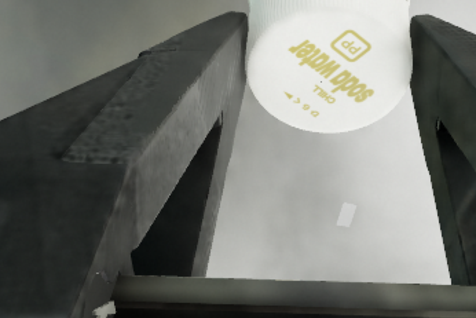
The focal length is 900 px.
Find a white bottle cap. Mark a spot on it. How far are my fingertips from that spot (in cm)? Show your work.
Where the fingertips would meet: at (328, 20), depth ≈ 16.3 cm
White bottle cap: at (334, 57), depth ≈ 15.5 cm
Ahead = object depth - fingertip depth = 15.5 - 16.3 = -0.8 cm
Right of the fingertips ≈ 0.1 cm
Down from the fingertips ≈ 0.7 cm
Distance = sqrt(ahead^2 + right^2 + down^2) = sqrt((-0.8)^2 + 0.1^2 + 0.7^2) = 1.1 cm
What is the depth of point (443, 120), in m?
0.136
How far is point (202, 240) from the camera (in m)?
0.133
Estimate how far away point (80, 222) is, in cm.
8.5
